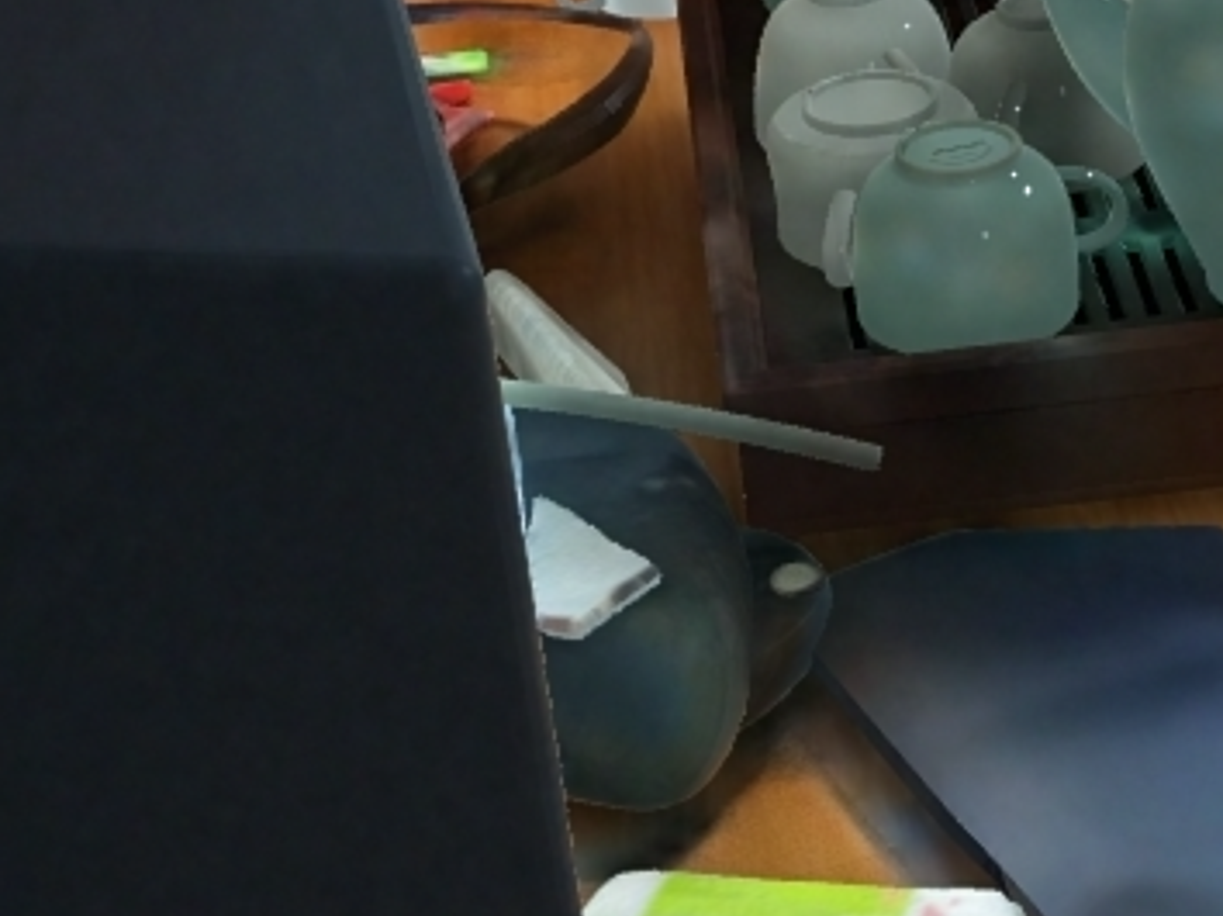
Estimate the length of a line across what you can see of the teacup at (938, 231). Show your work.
True size ~ 6.7 cm
Endpoints: (860, 192), (1077, 301)
Size in the image = sqrt((1077 - 860)**2 + (301 - 192)**2) = 243 px
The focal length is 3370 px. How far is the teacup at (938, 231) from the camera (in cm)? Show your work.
Depth = focal length * true size / size in the image = 3370 * 6.7 / 243 = 92.9 cm
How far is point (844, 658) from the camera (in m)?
0.854
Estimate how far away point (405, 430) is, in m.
0.422
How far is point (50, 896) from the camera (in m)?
0.483
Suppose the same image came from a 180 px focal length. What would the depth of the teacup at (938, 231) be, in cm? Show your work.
Depth = focal length * true size / size in the image = 180 * 6.7 / 243 = 5.0 cm
